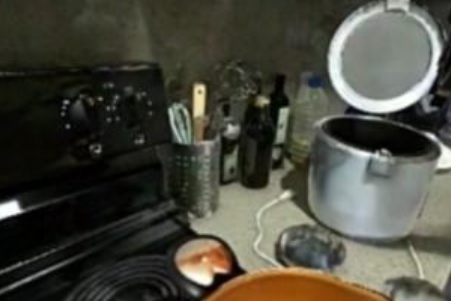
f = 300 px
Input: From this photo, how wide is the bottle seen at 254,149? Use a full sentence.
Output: A grasp on the bottle seen at 254,149 requires a jaw opening of about 8.1 cm.
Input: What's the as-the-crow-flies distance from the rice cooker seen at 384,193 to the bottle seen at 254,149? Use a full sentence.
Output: The rice cooker seen at 384,193 and the bottle seen at 254,149 are 32.5 cm apart.
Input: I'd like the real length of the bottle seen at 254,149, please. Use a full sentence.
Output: The span of the bottle seen at 254,149 along its longest direction is 21.2 cm.
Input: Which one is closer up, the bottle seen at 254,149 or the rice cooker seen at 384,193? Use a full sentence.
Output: The nearer to the camera, of the bottle seen at 254,149 and the rice cooker seen at 384,193, is the rice cooker.
